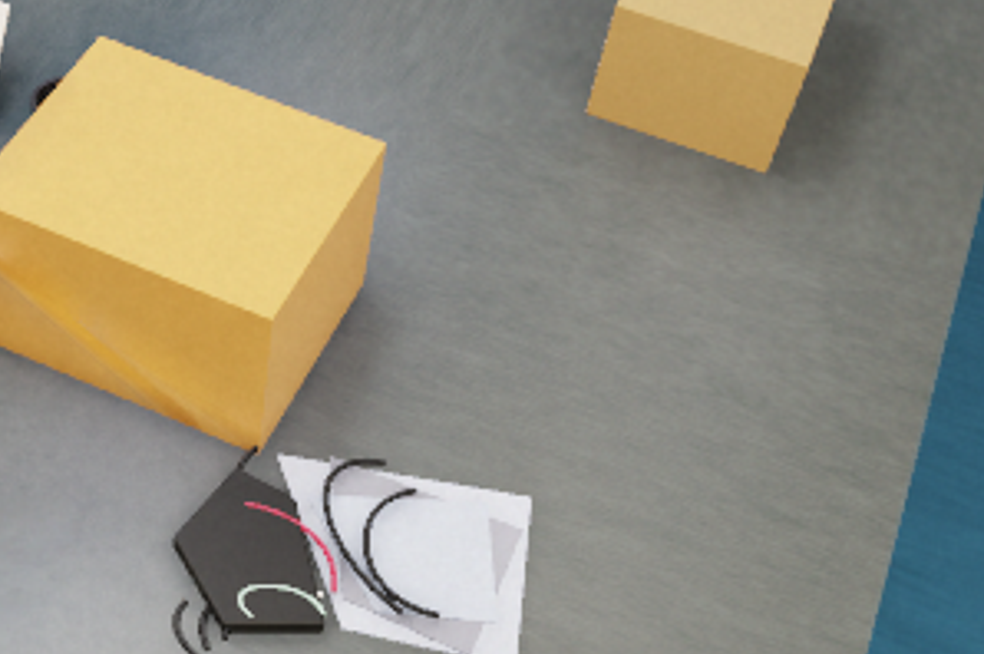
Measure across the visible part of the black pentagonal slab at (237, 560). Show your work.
Physical span: about 11.4 cm
Opposite edges: (188, 572), (306, 544)
Span in pixels = sqrt((306 - 188)^2 + (572 - 544)^2) = 121 px
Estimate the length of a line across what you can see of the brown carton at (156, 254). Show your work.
Physical span: about 32.7 cm
Opposite edges: (100, 389), (228, 85)
Span in pixels = sqrt((228 - 100)^2 + (389 - 85)^2) = 330 px
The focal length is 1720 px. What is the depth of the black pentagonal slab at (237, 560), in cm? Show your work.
Distance = focal length * physical span / span in pixels = 1720 * 11.4 / 121 = 162.0 cm
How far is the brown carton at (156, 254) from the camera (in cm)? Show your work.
Distance = focal length * physical span / span in pixels = 1720 * 32.7 / 330 = 170.4 cm
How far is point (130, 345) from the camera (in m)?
1.65
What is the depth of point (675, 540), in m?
1.67
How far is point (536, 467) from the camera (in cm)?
171.2
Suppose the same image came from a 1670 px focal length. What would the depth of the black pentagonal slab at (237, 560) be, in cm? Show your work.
Distance = focal length * physical span / span in pixels = 1670 * 11.4 / 121 = 157.3 cm
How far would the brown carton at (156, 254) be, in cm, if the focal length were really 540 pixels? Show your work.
Distance = focal length * physical span / span in pixels = 540 * 32.7 / 330 = 53.5 cm
